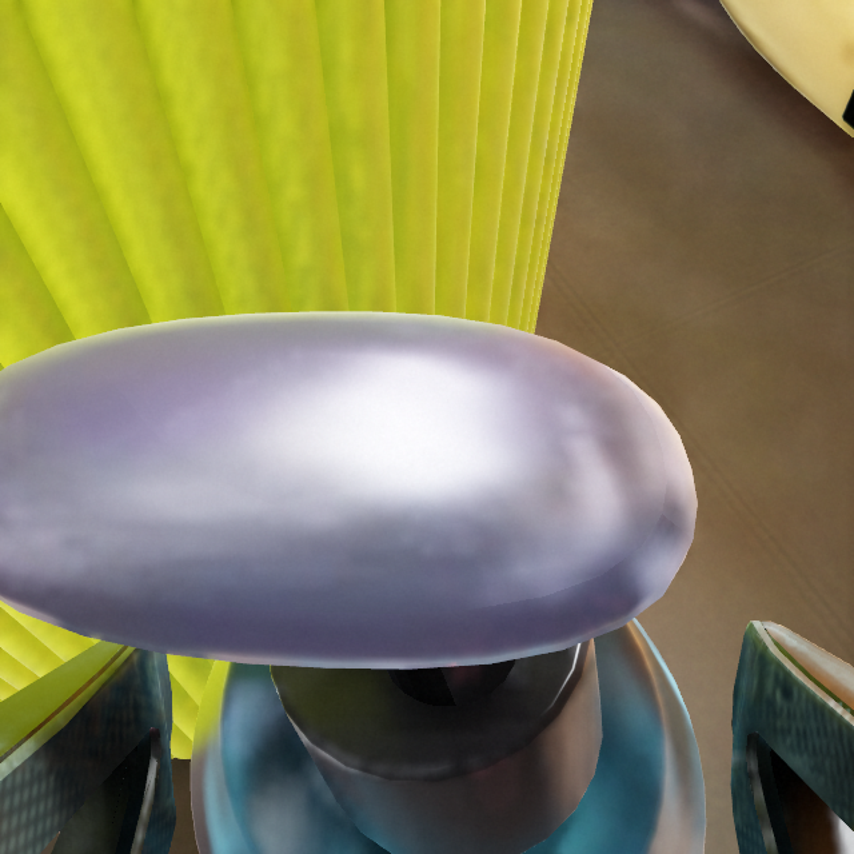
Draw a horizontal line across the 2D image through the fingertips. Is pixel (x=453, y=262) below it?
No.

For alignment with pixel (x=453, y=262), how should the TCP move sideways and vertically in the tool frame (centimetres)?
Needs 0 cm right and 3 cm up to point at pixel (x=453, y=262).

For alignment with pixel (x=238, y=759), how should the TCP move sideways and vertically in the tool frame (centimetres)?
Needs 3 cm left and 2 cm down to point at pixel (x=238, y=759).

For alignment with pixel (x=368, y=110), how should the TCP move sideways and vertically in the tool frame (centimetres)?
Needs 1 cm left and 6 cm up to point at pixel (x=368, y=110).

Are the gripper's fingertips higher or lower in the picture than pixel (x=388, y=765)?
In the picture, the gripper's fingertips appear higher than pixel (x=388, y=765).

